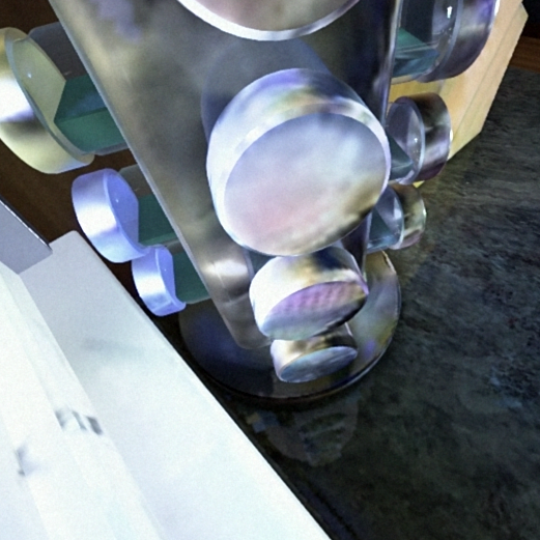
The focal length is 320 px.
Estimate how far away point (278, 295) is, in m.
0.112
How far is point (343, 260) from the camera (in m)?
0.118
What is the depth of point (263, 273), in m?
0.119
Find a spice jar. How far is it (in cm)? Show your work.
Location: (313, 137)
Edges: (206, 153), (385, 134)
Span in pixels = sqrt((385 - 206)^2 + (153 - 134)^2) = 180 px
True span ≈ 4.2 cm
Distance from the camera = focal length * true span / span in pixels = 320 * 4.2 / 180 = 7.5 cm
